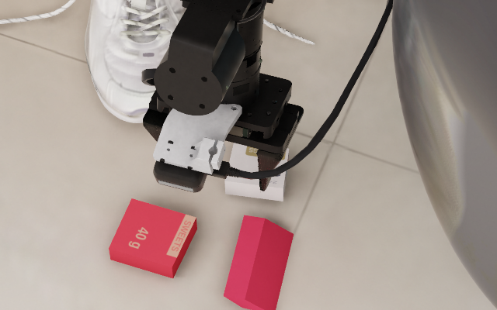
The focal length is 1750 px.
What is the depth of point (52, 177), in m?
1.629
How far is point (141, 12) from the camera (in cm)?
165.2
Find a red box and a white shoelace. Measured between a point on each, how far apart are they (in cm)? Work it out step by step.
Red box: pixel (143, 240), depth ≈ 156.5 cm
White shoelace: pixel (6, 21), depth ≈ 171.3 cm
Gap in the image plane ≈ 25.3 cm
Depth gap = 171.3 − 156.5 = 14.8 cm
Distance = √(gap in the image plane² + depth gap²) = √(25.3² + 14.8²) = 29.3 cm
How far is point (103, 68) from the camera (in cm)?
164.9
